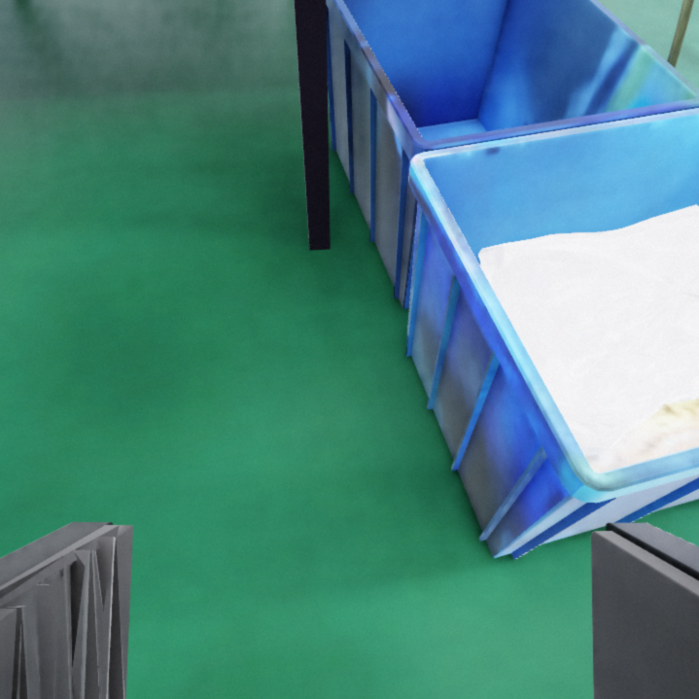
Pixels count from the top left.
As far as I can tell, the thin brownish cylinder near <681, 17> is 26.8 inches from the camera.
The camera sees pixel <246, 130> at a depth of 42.9 inches.
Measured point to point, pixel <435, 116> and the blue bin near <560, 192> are 21.0 inches apart.
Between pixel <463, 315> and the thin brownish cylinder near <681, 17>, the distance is 20.3 inches.
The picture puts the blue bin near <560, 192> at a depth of 25.0 inches.
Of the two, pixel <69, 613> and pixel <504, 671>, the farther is pixel <504, 671>.
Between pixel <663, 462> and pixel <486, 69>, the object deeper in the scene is pixel <486, 69>.
